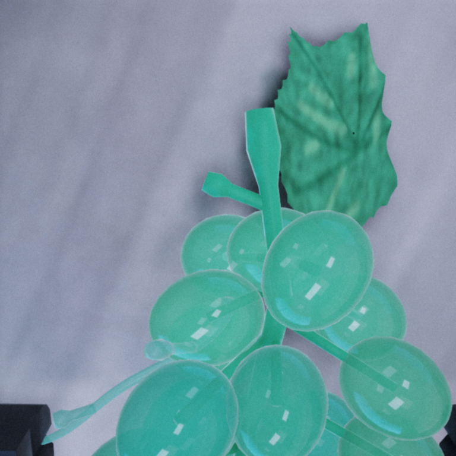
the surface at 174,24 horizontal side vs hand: Left
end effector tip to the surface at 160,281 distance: 38 millimeters
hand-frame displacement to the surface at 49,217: Left 44 millimeters, up 40 millimeters, forward 22 millimeters
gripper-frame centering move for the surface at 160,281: Left 19 millimeters, up 24 millimeters
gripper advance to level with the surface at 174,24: 22 millimeters
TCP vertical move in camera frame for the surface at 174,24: Up
